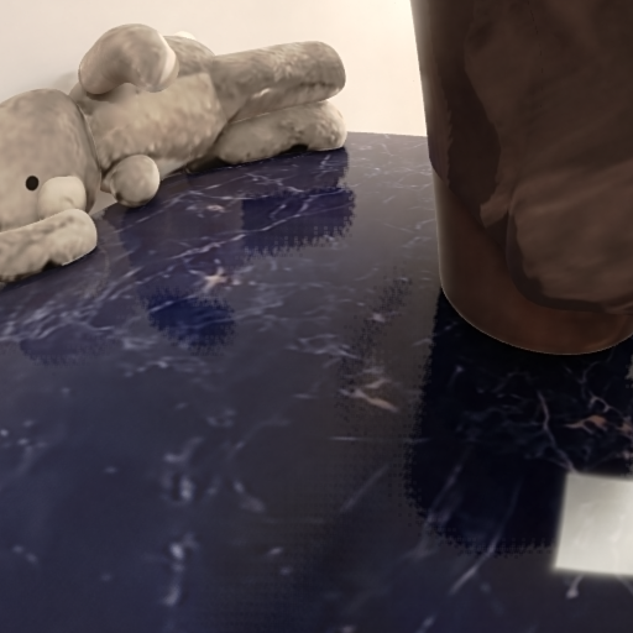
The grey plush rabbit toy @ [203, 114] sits 54 centimetres from the camera.
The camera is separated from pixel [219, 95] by 54 centimetres.
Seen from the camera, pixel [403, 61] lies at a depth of 140 centimetres.
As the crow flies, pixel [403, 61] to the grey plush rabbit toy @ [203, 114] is 121 centimetres.
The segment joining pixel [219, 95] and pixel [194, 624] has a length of 61 centimetres.
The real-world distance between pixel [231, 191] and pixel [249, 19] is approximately 53 centimetres.
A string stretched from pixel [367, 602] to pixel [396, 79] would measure 161 centimetres.
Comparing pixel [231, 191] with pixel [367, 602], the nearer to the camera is pixel [367, 602].
